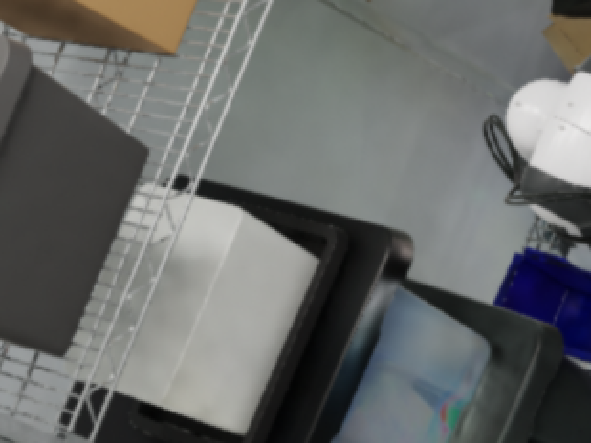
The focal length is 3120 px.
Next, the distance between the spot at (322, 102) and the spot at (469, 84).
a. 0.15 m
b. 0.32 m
b. 0.32 m

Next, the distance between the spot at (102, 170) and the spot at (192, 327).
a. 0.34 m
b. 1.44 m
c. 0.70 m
a. 0.34 m

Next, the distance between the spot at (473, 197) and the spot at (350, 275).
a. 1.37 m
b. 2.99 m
a. 1.37 m

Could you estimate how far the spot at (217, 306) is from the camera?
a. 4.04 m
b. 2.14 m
a. 4.04 m

